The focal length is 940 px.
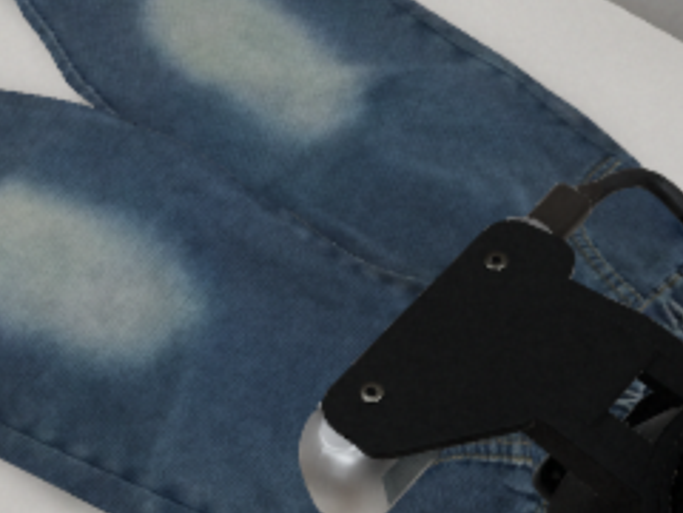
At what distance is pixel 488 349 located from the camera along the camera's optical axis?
222mm

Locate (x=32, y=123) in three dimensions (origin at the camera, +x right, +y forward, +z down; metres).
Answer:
(-0.190, 0.564, -0.082)

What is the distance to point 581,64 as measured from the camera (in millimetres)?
698

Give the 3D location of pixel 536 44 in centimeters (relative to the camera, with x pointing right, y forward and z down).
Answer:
(12.6, 70.1, -14.1)

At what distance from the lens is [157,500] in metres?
0.454

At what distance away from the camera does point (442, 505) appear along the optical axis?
477 mm

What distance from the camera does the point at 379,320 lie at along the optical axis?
522mm

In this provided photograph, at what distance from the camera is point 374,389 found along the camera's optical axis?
0.217m

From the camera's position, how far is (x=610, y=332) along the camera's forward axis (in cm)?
22.1

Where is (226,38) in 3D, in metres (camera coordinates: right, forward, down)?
(-0.079, 0.643, -0.145)

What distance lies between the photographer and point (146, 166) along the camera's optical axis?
0.553 m

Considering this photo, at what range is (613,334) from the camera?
22.1 centimetres
